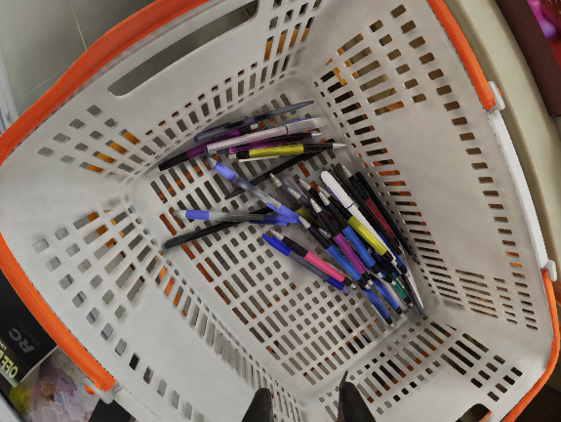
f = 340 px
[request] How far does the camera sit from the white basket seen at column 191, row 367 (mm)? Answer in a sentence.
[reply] The white basket seen at column 191, row 367 lies at roughly 275 mm from the camera.
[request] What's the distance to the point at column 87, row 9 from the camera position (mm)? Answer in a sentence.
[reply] Relative to the camera, the point at column 87, row 9 sits at a depth of 891 mm.
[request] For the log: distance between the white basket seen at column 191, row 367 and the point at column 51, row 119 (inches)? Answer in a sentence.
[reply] The distance from the white basket seen at column 191, row 367 to the point at column 51, row 119 is 8.9 in.
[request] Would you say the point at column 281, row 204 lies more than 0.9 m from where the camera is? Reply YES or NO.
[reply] NO
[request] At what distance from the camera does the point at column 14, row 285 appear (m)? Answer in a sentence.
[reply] The range from the camera to the point at column 14, row 285 is 0.154 m.
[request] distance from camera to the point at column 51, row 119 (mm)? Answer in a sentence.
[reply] Looking through the camera, the point at column 51, row 119 is about 159 mm away.
